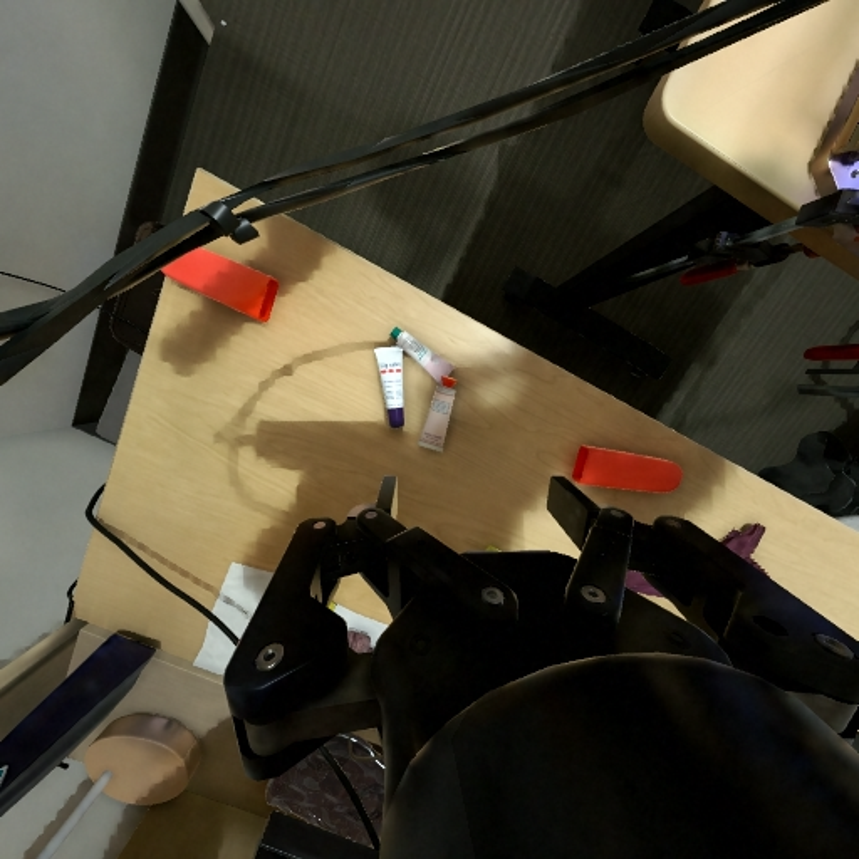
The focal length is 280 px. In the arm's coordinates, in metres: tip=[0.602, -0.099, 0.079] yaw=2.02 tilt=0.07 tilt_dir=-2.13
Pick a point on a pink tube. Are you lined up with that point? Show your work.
Pink tube: at (433, 430)
Where the gripper would land: (451, 431)
Offset right in the image ≈ -0.020 m
Offset up in the image ≈ 0.003 m
Image right, in the arm's axes = (cos(yaw), sin(yaw)) = (cos(2.02), sin(2.02)) = (-0.434, 0.901)
Image up, in the arm's axes = (-sin(yaw), cos(yaw)) = (-0.901, -0.434)
Move = offset right × image right + offset up × image up = -0.020 × (-0.434, 0.901) + 0.003 × (-0.901, -0.434) = (0.006, -0.019) m
New position = tip + move = (0.602, -0.099) + (0.006, -0.019) = (0.608, -0.118) m
Length of the move = √(0.006² + (-0.019)²) = 0.01992 m
Lined up (within 0.02 m)? 0.01992 < 0.02, so yes
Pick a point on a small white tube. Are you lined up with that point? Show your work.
Small white tube: at (416, 348)
Where the gripper would land: (451, 431)
Offset right in the image ≈ -0.039 m
Offset up in the image ≈ 0.088 m
Image right, in the arm's axes = (cos(yaw), sin(yaw)) = (cos(2.02), sin(2.02)) = (-0.434, 0.901)
Image up, in the arm's axes = (-sin(yaw), cos(yaw)) = (-0.901, -0.434)
Move = offset right × image right + offset up × image up = -0.039 × (-0.434, 0.901) + 0.088 × (-0.901, -0.434) = (-0.062, -0.073) m
New position = tip + move = (0.602, -0.099) + (-0.062, -0.073) = (0.540, -0.172) m
Length of the move = √((-0.062)² + (-0.073)²) = 0.096 m
Lined up (within 0.02 m)? 0.096 ≥ 0.02, so no
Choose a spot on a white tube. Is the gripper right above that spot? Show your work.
White tube: at (388, 361)
Where the gripper would land: (451, 431)
Offset right in the image ≈ -0.068 m
Offset up in the image ≈ 0.074 m
Image right, in the arm's axes = (cos(yaw), sin(yaw)) = (cos(2.02), sin(2.02)) = (-0.434, 0.901)
Image up, in the arm's axes = (-sin(yaw), cos(yaw)) = (-0.901, -0.434)
Move = offset right × image right + offset up × image up = -0.068 × (-0.434, 0.901) + 0.074 × (-0.901, -0.434) = (-0.037, -0.093) m
New position = tip + move = (0.602, -0.099) + (-0.037, -0.093) = (0.565, -0.192) m
Length of the move = √((-0.037)² + (-0.093)²) = 0.100 m
Lined up (within 0.02 m)? 0.100 ≥ 0.02, so no
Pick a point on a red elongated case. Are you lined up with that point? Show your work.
Red elongated case: at (588, 462)
Where the gripper would land: (451, 431)
Offset right in the image ≈ 0.145 m
Offset up in the image ≈ -0.027 m
Image right, in the arm's axes = (cos(yaw), sin(yaw)) = (cos(2.02), sin(2.02)) = (-0.434, 0.901)
Image up, in the arm's axes = (-sin(yaw), cos(yaw)) = (-0.901, -0.434)
Move = offset right × image right + offset up × image up = 0.145 × (-0.434, 0.901) + (-0.027) × (-0.901, -0.434) = (-0.039, 0.142) m
New position = tip + move = (0.602, -0.099) + (-0.039, 0.142) = (0.563, 0.043) m
Length of the move = √((-0.039)² + 0.142²) = 0.147 m
Lined up (within 0.02 m)? 0.147 ≥ 0.02, so no
